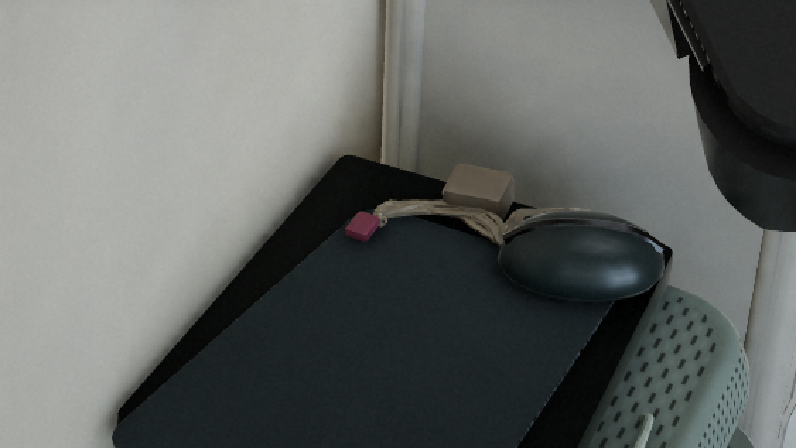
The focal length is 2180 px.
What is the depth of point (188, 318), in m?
1.26
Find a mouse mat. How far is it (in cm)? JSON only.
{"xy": [389, 417], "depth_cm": 119.8}
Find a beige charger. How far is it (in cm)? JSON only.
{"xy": [485, 202], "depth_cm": 132.7}
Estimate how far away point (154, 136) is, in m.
1.15
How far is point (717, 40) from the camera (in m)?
0.85
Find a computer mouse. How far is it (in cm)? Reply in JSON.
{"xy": [590, 249], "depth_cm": 127.1}
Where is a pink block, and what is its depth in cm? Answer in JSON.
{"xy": [362, 221], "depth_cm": 132.2}
